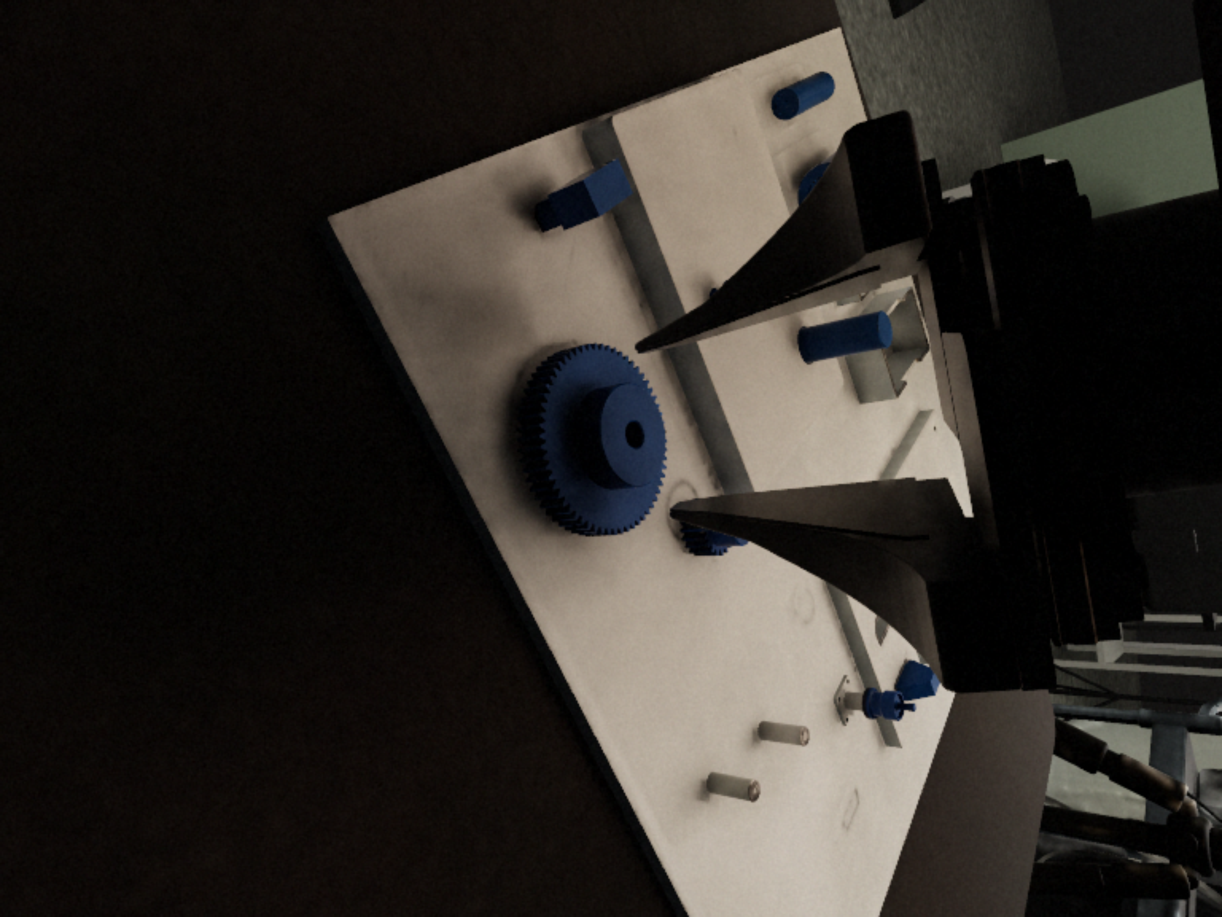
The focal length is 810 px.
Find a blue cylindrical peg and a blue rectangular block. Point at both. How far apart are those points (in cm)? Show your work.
Blue cylindrical peg: at (867, 325), depth ≈ 34.0 cm
Blue rectangular block: at (597, 201), depth ≈ 24.5 cm
Offset across the image ≈ 11.4 cm
Depth offset = 34.0 - 24.5 = 9.5 cm
Total distance = √(offset across the image² + depth offset²) = √(11.4² + 9.5²) = 14.8 cm
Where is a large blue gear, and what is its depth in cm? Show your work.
Position in the image: (602, 406)
Opposite edges: (591, 343), (591, 536)
Size in pixels = 536 - 343 = 193 px
Real size ≈ 6.1 cm
Depth = focal length × real size / size in pixels = 810 × 6.1 / 193 = 25.6 cm
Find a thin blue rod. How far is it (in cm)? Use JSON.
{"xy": [785, 110], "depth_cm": 39.1}
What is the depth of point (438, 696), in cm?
22.3
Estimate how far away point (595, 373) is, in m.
0.260
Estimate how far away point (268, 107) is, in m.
0.202
